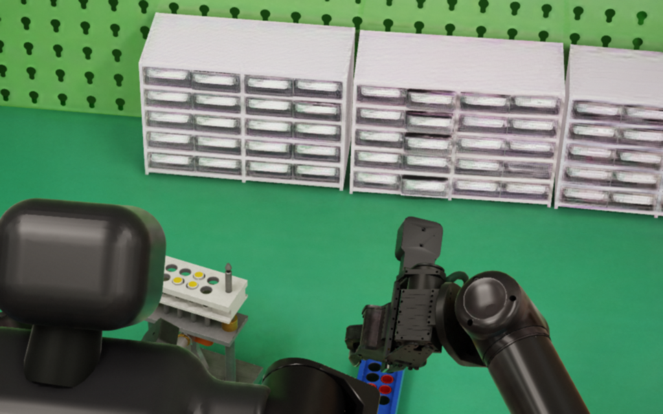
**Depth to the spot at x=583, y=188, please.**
2.74 m

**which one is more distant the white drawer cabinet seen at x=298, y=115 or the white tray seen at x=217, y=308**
The white drawer cabinet

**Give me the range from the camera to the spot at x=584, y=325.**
2.56 m

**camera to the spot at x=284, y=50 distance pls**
2.71 m

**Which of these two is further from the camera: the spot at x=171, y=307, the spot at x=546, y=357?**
The spot at x=171, y=307

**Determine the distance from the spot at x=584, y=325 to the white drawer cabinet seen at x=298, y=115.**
0.56 m

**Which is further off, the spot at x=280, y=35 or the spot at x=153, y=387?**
The spot at x=280, y=35

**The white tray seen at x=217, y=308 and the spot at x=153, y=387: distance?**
0.68 m

